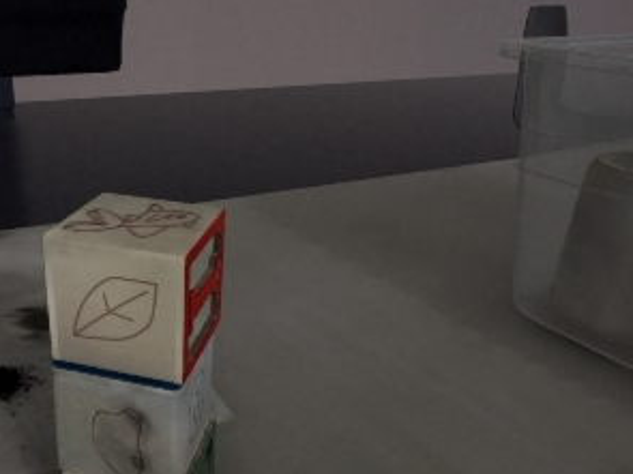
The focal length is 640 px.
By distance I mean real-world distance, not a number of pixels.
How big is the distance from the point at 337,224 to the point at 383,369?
154 mm

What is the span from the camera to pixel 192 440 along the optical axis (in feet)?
0.478

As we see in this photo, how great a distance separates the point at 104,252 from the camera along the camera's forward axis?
4.67 inches

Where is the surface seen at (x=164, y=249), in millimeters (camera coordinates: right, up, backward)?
(-29, -3, -119)

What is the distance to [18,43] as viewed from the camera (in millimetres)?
719

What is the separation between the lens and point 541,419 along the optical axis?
235 millimetres

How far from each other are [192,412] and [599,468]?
0.460 feet

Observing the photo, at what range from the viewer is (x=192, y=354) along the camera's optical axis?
133 millimetres

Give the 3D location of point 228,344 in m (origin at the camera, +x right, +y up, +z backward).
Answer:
(-0.036, -0.044, -0.254)

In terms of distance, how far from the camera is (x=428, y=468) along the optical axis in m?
0.203

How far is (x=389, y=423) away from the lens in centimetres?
22.1

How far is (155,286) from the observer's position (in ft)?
0.393

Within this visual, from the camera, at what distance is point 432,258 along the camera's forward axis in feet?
1.175

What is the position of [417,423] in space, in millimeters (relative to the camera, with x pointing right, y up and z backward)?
(33, -64, -223)

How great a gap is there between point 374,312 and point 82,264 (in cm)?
19.0
